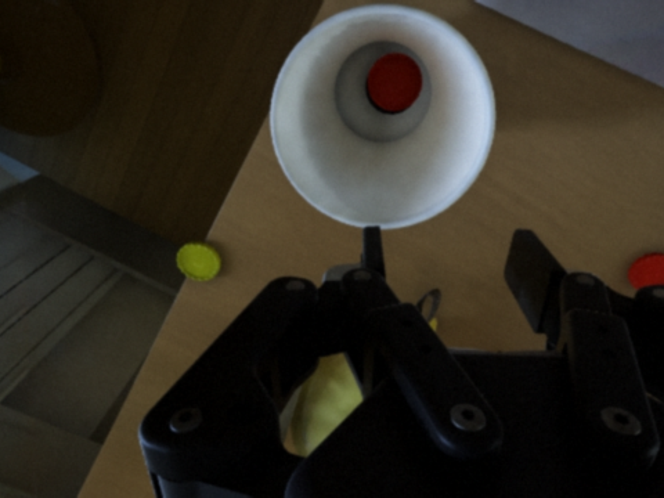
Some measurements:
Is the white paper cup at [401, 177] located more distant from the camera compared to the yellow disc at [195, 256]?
no
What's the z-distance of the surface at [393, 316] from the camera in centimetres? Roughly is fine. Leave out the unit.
10
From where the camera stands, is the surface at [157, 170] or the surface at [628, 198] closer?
surface at [628, 198]
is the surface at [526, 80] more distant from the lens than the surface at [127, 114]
no
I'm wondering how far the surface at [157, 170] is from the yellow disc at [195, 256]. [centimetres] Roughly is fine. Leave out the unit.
86
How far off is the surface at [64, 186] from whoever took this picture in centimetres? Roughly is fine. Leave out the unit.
116
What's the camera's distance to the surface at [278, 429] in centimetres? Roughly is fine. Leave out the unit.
8
